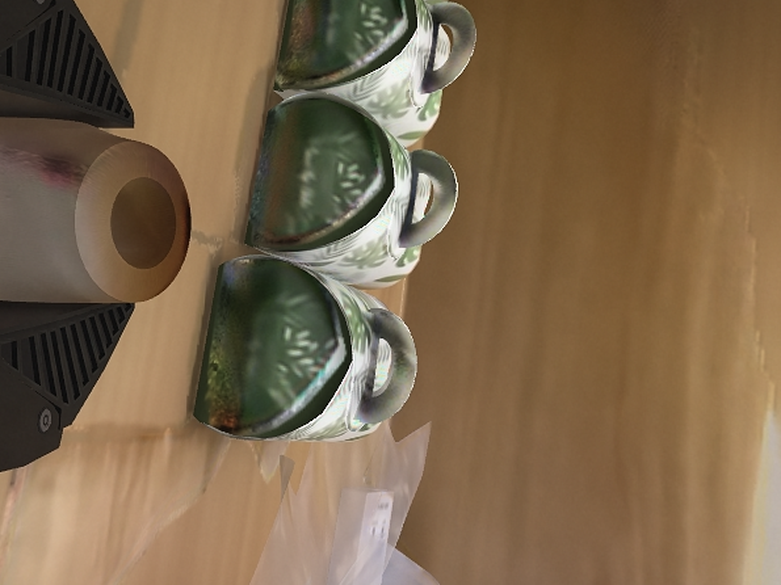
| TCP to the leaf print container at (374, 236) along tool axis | 4.1 inches |
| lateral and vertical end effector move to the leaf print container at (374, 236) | right by 2.8 inches, then down by 0.4 inches |
